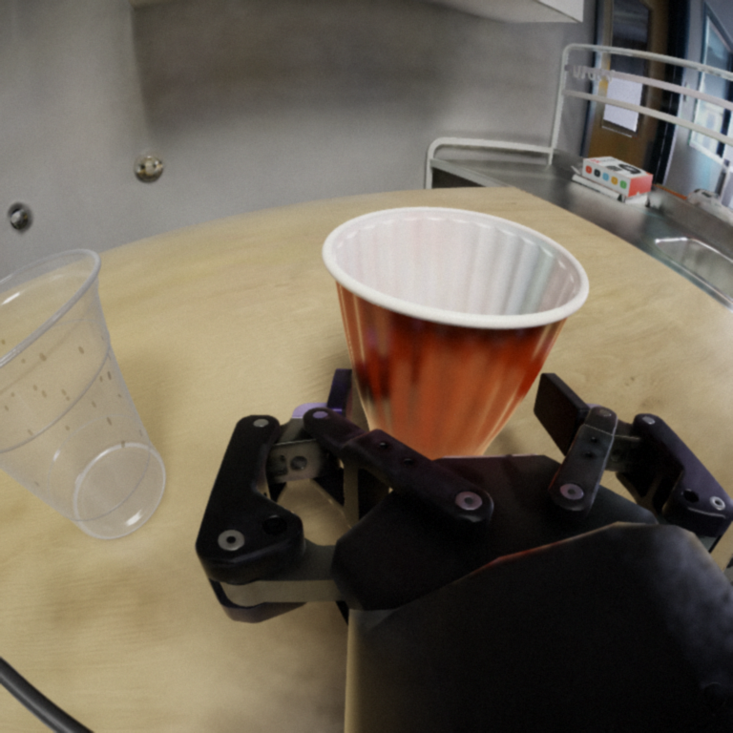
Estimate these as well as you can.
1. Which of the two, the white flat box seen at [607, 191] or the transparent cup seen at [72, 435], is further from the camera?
the white flat box
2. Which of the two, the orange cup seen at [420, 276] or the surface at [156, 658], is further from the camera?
the orange cup seen at [420, 276]
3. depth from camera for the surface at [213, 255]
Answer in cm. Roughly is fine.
around 40 centimetres
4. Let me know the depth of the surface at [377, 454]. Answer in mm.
around 89 millimetres
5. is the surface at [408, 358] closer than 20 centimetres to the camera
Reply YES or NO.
YES
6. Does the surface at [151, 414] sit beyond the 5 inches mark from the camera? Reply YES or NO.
YES
